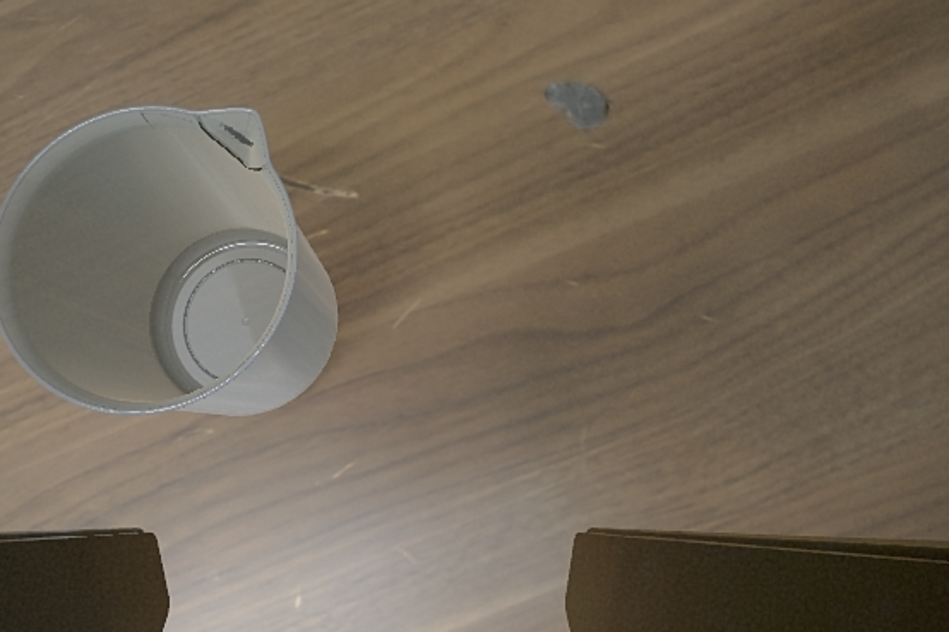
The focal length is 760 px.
1. whats the distance to the measuring cup at pixel (x=192, y=276) from the gripper fingers
Around 8.4 in, I'd say.
2. The point at (x=889, y=304), left or right of the fingertips, and how much?
Estimate: 6.8 in right.
3. Does the end effector need a leftward or rightward shift to align with the point at (x=925, y=53)?
Pretty sure it's right.
4. The point at (x=929, y=125) sideways from the fingers: how far?
Roughly 7.5 in right.
5. To aim the TCP right at the point at (x=925, y=53), is that up or down in the image?
Camera frame says up.
